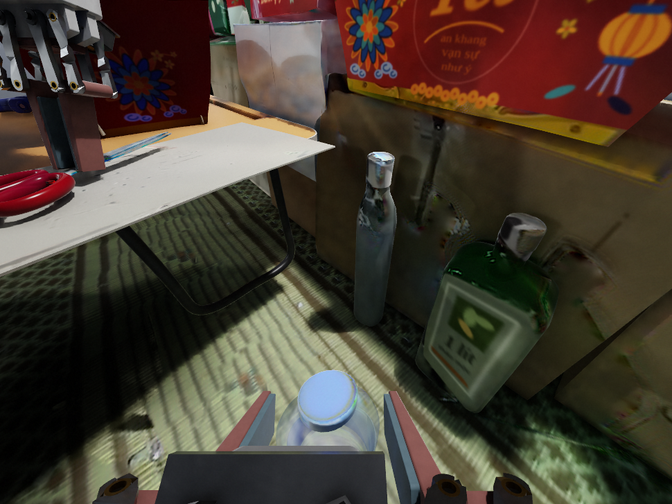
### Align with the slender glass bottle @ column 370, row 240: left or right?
Right!

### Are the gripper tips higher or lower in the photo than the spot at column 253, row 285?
The gripper tips are lower in the photo.

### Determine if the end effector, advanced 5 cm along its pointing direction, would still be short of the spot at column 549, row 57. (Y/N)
N

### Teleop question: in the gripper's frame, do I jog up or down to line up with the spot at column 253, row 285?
It's up in the gripper's frame.

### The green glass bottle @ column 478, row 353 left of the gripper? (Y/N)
N

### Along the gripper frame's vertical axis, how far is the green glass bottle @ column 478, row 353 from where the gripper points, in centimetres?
It's 1.9 cm down.

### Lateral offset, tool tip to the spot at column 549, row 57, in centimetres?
Looks like 16.3 cm to the right.

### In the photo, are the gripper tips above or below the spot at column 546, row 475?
In the photo, the gripper tips are above the spot at column 546, row 475.

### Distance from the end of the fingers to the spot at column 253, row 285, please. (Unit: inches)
15.2 in.

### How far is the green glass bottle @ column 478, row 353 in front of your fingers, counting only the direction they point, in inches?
5.7 in more.

